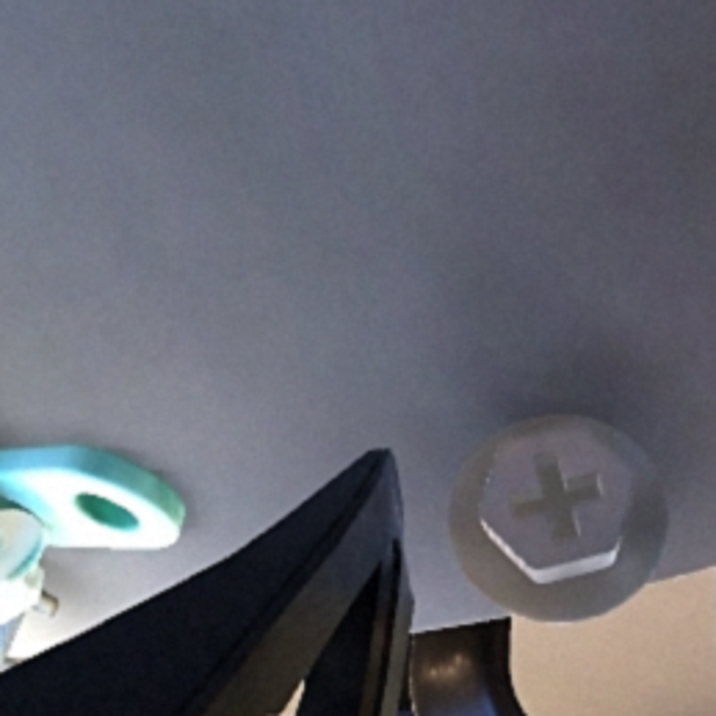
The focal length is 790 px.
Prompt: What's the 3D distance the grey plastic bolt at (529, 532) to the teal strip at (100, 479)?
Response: around 93 mm

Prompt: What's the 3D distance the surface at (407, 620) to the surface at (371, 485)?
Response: around 23 mm

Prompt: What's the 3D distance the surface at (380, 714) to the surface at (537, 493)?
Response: around 39 mm

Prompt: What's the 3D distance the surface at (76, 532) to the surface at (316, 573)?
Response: around 134 mm

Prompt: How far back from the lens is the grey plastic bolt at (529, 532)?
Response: around 104 mm

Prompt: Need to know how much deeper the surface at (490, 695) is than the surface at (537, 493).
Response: around 170 mm

